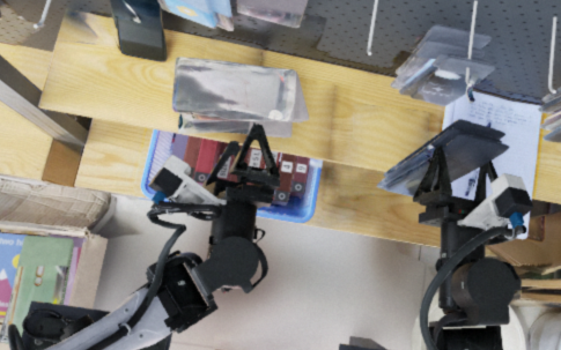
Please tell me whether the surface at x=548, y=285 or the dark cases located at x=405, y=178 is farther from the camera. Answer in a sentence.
Between the surface at x=548, y=285 and the dark cases located at x=405, y=178, the greater distance from the camera belongs to the surface at x=548, y=285.
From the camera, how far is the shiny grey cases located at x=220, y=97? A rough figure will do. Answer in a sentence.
The distance from the camera to the shiny grey cases located at x=220, y=97 comes out to 38 in.
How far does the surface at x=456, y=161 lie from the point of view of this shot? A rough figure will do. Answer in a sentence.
The distance between the lens and the surface at x=456, y=161 is 31 in.
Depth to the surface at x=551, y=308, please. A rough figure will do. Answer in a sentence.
The distance between the lens and the surface at x=551, y=308 is 58 in.
